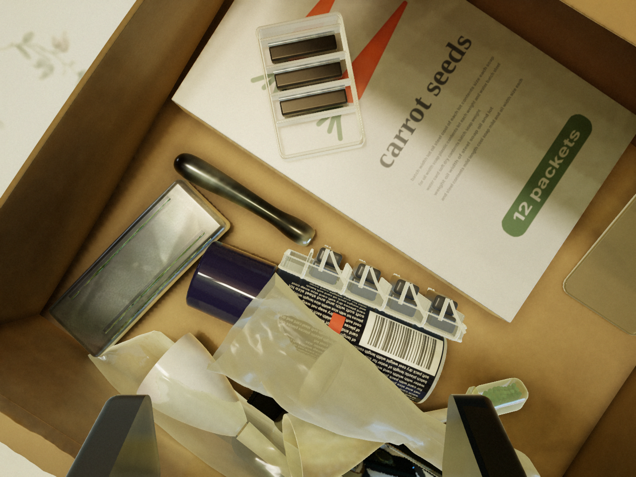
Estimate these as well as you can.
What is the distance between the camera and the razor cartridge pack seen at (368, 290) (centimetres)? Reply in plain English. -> I'd estimate 25.2 centimeters.
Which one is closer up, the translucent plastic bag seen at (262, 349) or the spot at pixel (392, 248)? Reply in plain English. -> The translucent plastic bag seen at (262, 349) is closer.
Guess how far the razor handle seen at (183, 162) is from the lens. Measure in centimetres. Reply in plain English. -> The camera is 27.6 centimeters from the razor handle seen at (183, 162).
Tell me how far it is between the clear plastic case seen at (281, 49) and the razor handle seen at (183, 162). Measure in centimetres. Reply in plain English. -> approx 7.3 centimeters
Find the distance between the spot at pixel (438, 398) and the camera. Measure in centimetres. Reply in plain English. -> About 29.5 centimeters.
